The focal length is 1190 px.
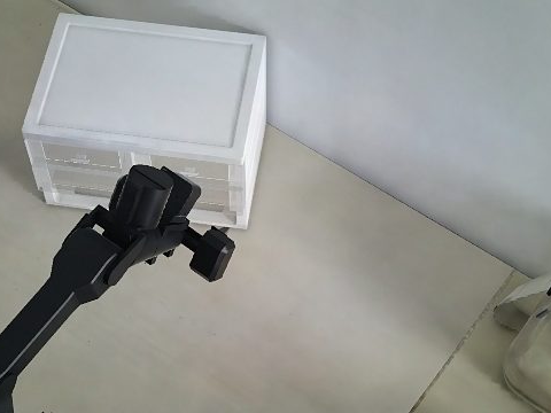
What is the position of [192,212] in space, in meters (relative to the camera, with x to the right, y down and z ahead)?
(-0.142, 0.011, 2.030)

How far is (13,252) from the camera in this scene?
1995 millimetres

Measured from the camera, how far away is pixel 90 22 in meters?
1.961

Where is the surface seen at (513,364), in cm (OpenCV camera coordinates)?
(35.7, 23.6, 179.9)

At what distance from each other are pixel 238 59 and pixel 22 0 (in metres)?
0.593

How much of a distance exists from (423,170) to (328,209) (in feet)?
0.618

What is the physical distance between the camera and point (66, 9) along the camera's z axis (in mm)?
2289

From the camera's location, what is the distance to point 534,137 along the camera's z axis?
5.636 feet

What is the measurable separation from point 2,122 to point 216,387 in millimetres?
651

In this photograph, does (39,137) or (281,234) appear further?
(281,234)

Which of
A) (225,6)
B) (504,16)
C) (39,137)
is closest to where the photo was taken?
(504,16)

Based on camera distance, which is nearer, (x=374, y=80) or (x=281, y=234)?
(x=374, y=80)

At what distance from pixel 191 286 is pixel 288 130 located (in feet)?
1.148

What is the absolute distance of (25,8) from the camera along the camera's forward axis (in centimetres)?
229.0

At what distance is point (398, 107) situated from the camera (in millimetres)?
1868

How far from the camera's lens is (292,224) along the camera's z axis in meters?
2.031

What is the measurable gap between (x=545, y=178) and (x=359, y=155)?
0.372 meters

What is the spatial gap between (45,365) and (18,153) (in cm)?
42.1

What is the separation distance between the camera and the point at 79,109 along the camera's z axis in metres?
1.867

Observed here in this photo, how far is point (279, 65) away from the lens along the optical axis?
1.992 meters

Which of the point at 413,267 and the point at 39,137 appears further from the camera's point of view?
the point at 413,267

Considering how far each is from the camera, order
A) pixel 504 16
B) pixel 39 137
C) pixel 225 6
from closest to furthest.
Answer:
pixel 504 16 < pixel 39 137 < pixel 225 6

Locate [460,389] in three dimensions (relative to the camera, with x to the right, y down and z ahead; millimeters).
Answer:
(289, 286, 1871)
